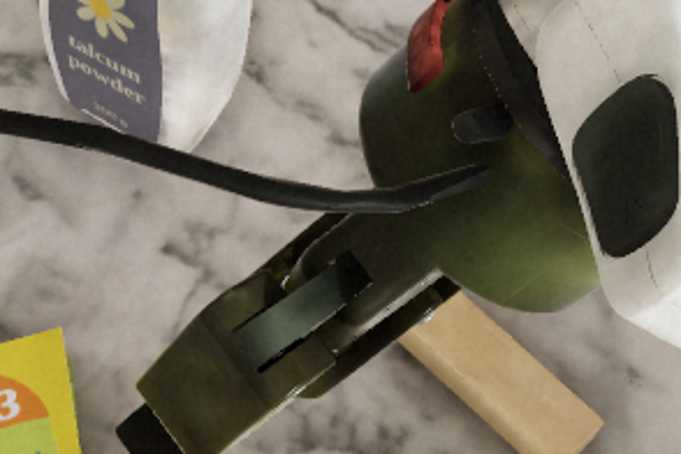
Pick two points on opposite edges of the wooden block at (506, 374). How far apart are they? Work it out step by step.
Real size ≈ 2.7 cm
Endpoints: (474, 410), (527, 353)
Apparent size = sqrt((527 - 474)^2 + (410 - 353)^2) = 78 px
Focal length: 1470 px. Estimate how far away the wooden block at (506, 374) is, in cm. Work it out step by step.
Depth = focal length * real size / apparent size = 1470 * 2.7 / 78 = 50.9 cm
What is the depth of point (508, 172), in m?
0.308
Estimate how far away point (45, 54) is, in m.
0.569
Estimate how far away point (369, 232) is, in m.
0.330
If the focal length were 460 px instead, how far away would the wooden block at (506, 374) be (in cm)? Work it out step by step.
Depth = focal length * real size / apparent size = 460 * 2.7 / 78 = 15.9 cm
